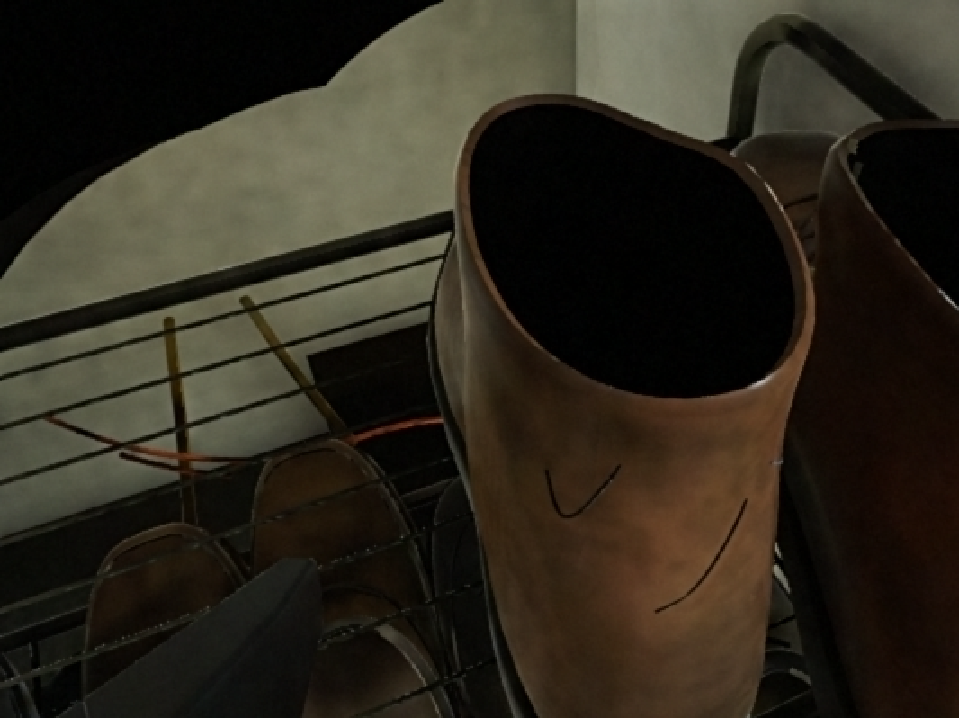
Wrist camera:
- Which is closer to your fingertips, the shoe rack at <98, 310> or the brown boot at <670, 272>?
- The brown boot.
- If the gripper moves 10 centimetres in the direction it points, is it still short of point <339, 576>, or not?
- Yes.
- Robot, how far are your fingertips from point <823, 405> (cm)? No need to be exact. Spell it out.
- Twelve centimetres.
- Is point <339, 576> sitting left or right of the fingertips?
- Left.
